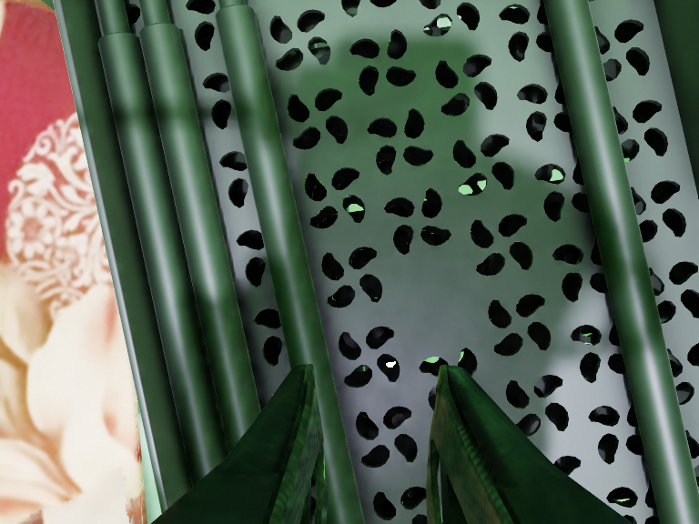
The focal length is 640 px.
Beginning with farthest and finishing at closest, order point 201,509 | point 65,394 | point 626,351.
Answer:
point 65,394
point 626,351
point 201,509

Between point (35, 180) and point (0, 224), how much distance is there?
6.5 cm

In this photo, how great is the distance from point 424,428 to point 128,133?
4.84 inches

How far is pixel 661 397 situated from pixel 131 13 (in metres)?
0.210

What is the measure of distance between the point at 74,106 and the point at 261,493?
0.758 metres

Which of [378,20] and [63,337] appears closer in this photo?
[378,20]

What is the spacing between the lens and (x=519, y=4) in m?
0.191

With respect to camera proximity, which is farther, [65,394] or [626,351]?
[65,394]

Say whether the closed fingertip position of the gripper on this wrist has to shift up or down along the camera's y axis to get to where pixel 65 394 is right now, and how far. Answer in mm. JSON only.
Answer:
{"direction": "down", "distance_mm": 128}

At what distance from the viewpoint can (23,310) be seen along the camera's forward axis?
0.731 m

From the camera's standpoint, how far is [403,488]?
0.192 meters

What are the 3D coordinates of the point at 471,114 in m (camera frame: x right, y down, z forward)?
(0.037, -0.044, 0.192)

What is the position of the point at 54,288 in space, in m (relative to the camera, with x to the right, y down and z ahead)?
(-0.338, 0.031, 0.729)

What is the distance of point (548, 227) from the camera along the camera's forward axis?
191mm

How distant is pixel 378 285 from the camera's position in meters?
0.228

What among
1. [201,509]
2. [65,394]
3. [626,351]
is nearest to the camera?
[201,509]

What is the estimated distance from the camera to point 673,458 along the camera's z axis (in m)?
0.177

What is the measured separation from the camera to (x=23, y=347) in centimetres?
73.0

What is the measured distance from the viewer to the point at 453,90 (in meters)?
0.192

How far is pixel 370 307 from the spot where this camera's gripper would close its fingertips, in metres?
0.084

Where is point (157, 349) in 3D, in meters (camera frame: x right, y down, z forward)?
(-0.056, 0.026, 0.186)

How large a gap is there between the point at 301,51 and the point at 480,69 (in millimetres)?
64

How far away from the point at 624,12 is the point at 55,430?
0.732 m

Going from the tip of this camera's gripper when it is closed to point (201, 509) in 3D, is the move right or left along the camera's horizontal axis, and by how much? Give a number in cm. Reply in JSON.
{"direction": "left", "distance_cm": 1.9}

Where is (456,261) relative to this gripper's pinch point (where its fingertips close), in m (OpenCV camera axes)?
(0.028, -0.023, 0.083)

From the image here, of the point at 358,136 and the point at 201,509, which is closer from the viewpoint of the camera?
the point at 201,509

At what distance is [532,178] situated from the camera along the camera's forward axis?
19.1cm
